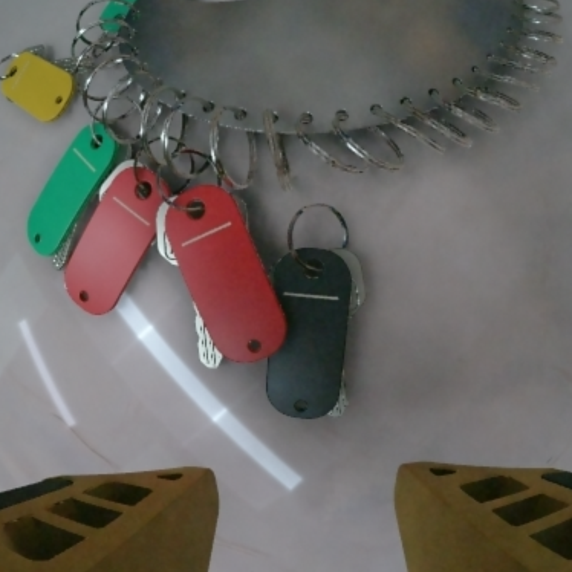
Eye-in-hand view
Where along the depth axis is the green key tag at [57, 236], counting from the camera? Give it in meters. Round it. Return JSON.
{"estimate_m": 0.10}

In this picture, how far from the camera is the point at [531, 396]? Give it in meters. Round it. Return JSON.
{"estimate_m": 0.10}

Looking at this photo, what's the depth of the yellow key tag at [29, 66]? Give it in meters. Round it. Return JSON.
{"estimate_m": 0.09}

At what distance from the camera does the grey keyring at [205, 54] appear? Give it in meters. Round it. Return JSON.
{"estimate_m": 0.09}

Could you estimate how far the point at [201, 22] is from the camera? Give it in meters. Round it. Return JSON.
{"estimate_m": 0.09}

